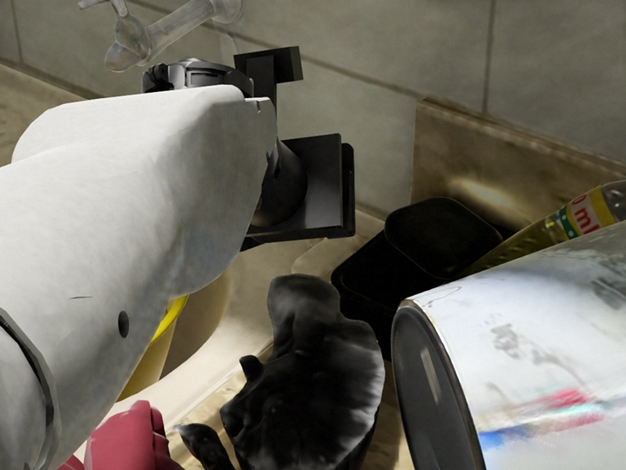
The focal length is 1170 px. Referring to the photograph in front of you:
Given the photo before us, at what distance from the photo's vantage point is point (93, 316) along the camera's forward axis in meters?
0.415

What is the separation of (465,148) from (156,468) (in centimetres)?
41.5

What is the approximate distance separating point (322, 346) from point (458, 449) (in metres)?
0.178

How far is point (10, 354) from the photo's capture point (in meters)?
0.378

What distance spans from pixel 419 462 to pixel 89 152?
1.317 feet

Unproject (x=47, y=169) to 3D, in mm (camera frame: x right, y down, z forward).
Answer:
(-107, -26, 470)

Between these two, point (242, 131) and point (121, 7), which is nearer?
point (242, 131)

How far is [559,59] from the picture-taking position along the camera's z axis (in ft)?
2.996

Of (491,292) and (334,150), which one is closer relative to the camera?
(491,292)

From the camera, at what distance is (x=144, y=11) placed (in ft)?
3.876

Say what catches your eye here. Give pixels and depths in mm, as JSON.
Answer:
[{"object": "tap", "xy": [122, 57], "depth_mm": 994}, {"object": "black rounded block", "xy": [430, 229], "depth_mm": 971}, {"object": "black clothes", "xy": [324, 430], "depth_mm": 787}]

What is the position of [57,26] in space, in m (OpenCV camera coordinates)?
(-0.280, -0.229, 1.279)

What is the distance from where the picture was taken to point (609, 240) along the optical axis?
732 mm

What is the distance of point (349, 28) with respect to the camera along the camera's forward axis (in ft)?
3.372

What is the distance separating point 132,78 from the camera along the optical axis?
1.243 metres

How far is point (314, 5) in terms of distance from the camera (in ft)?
3.413

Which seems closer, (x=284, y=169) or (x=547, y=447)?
(x=547, y=447)

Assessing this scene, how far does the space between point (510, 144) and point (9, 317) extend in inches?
25.23
